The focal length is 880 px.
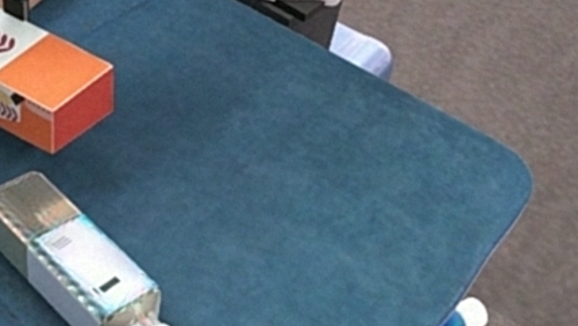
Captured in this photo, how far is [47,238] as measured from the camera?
707mm

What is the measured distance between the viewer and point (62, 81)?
2.539 feet

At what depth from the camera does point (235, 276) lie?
786 millimetres

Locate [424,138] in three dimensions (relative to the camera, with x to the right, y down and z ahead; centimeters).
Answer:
(15.1, -2.6, 98.0)

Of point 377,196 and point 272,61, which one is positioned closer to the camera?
point 377,196

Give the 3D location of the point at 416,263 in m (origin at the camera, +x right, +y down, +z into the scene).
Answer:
(0.122, 0.096, 0.839)

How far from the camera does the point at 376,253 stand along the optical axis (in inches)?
33.01

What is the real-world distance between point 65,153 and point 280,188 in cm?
21.0

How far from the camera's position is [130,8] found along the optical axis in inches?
41.40

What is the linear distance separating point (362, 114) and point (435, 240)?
190 millimetres

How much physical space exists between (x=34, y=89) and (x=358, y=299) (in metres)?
0.335

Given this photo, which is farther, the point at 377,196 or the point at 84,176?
the point at 377,196

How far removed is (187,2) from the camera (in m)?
1.084

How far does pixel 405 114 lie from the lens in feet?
3.301

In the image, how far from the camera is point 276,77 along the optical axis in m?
1.009

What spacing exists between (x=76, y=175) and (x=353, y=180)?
275 mm
